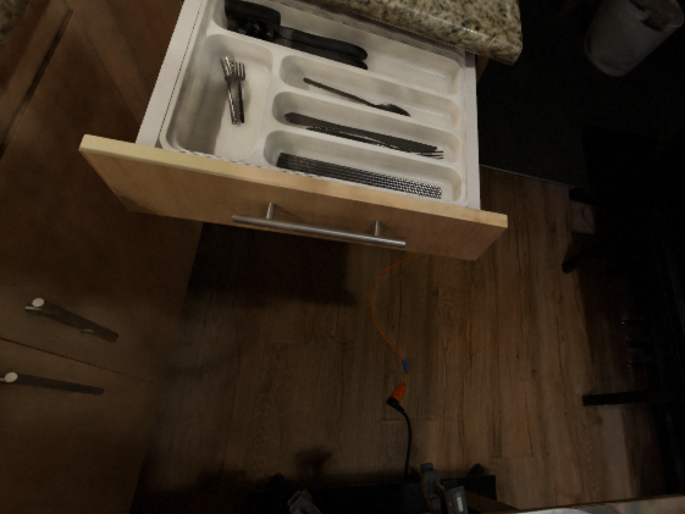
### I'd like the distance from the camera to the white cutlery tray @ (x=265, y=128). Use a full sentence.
In this image, the depth of the white cutlery tray @ (x=265, y=128) is roughly 0.55 meters.

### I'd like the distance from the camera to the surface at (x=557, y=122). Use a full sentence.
In this image, the depth of the surface at (x=557, y=122) is roughly 1.67 meters.

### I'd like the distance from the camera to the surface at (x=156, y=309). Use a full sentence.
In this image, the depth of the surface at (x=156, y=309) is roughly 0.99 meters.

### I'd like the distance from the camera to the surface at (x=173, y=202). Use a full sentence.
In this image, the depth of the surface at (x=173, y=202) is roughly 0.54 meters.

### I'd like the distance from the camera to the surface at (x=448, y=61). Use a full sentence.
In this image, the depth of the surface at (x=448, y=61) is roughly 0.64 meters.

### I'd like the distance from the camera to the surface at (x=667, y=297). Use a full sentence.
In this image, the depth of the surface at (x=667, y=297) is roughly 0.81 meters.

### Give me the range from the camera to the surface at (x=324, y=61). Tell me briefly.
The surface at (x=324, y=61) is at a depth of 0.60 meters.

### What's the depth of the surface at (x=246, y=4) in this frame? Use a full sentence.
The picture puts the surface at (x=246, y=4) at a depth of 0.62 meters.

